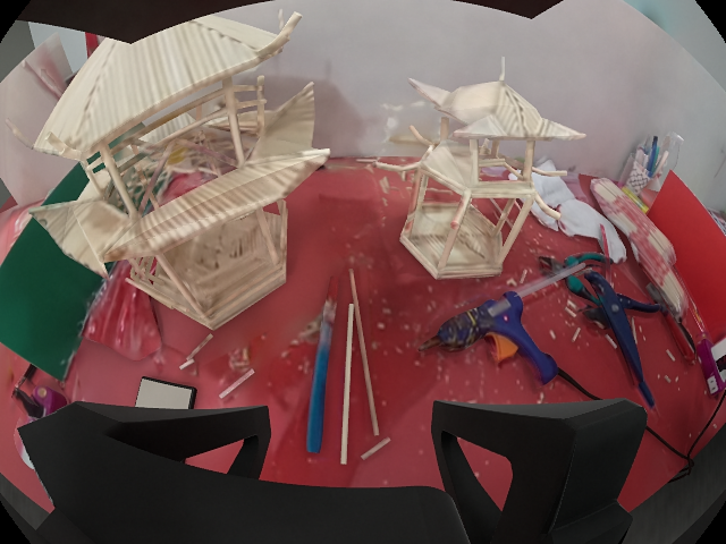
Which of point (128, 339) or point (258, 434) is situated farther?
point (128, 339)

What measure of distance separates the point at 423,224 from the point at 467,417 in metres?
0.334

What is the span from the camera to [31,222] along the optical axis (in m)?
0.204

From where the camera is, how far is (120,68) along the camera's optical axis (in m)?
0.110

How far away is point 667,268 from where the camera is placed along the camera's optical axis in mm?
311

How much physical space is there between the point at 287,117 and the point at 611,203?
1.881 feet

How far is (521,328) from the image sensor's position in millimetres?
274

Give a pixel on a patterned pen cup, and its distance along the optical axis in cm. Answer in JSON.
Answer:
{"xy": [644, 168], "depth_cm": 41.6}

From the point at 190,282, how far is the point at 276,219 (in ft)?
0.462

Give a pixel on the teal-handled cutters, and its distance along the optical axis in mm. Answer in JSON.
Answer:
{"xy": [554, 266], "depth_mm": 336}

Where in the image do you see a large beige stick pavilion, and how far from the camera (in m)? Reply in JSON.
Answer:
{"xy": [213, 268], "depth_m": 0.329}

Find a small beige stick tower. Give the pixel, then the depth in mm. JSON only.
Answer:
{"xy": [433, 235], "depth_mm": 371}

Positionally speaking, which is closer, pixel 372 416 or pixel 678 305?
pixel 372 416

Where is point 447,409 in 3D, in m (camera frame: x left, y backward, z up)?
(-0.027, -0.084, -0.043)

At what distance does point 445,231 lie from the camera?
0.375m

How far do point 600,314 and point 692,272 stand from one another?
0.346 metres

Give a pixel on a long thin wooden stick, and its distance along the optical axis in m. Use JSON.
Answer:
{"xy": [345, 417], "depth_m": 0.236}

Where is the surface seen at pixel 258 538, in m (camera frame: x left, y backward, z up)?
(0.011, -0.020, -0.027)

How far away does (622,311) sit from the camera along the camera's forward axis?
274 mm

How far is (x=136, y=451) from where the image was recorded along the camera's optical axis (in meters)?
0.027

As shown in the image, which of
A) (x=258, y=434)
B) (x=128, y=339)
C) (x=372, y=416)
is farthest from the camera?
(x=128, y=339)

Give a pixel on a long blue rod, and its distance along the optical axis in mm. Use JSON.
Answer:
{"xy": [318, 427], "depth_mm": 227}

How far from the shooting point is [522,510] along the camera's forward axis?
0.036m
